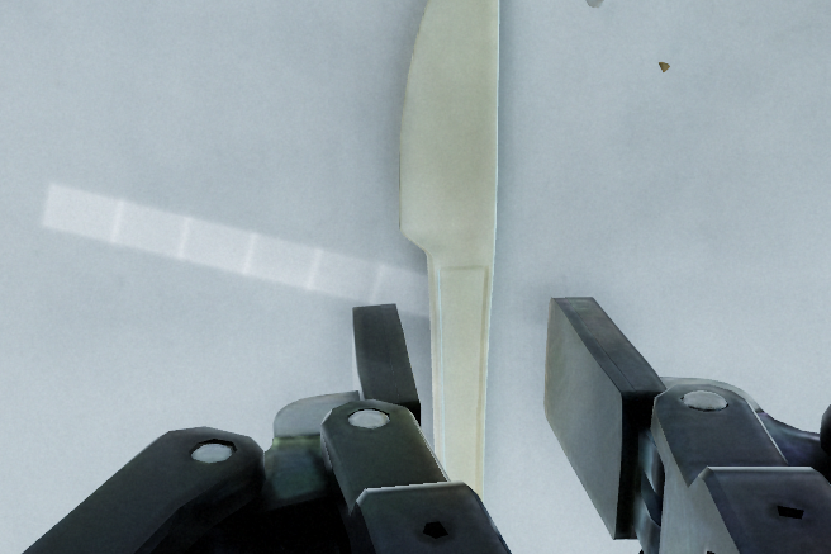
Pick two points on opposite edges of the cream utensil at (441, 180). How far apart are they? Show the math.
Actual size ≈ 1.7 cm
Endpoints: (399, 180), (497, 182)
Size in the image = √((497 − 399)² + (182 − 180)²) = 98 px
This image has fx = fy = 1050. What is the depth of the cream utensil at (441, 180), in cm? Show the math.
Distance = focal length × actual size ÷ size in the image = 1050 × 1.7 ÷ 98 = 18.2 cm
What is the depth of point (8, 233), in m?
0.18
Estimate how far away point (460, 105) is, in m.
0.17
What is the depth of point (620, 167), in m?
0.18
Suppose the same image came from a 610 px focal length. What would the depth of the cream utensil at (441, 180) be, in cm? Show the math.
Distance = focal length × actual size ÷ size in the image = 610 × 1.7 ÷ 98 = 10.6 cm
